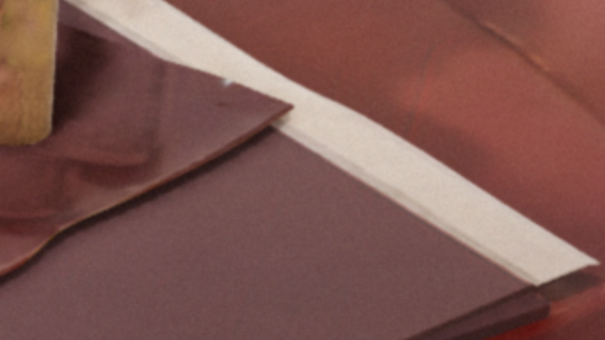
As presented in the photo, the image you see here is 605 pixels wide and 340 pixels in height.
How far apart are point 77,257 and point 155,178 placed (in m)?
0.048

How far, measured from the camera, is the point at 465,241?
1425 mm

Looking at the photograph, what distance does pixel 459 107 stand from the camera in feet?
4.979

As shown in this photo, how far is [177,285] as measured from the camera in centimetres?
139.1

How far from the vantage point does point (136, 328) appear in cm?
136.8

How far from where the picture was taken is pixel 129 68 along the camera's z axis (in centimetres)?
150.5

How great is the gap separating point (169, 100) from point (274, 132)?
1.35 inches

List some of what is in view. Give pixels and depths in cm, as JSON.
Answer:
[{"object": "light wooden dowel", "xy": [13, 48], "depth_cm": 143.9}]

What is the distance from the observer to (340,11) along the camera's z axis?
1572 millimetres

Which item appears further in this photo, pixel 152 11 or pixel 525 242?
pixel 152 11

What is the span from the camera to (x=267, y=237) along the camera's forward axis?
1.420m

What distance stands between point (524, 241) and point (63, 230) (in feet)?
0.433

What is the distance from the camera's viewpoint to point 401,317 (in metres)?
1.384

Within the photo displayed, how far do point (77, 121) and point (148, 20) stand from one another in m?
0.077

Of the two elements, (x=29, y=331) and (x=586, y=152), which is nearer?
(x=29, y=331)

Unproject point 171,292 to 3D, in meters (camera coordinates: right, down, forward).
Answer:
(-0.036, 0.034, 1.387)

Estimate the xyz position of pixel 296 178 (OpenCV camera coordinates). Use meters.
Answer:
(-0.002, 0.003, 1.453)
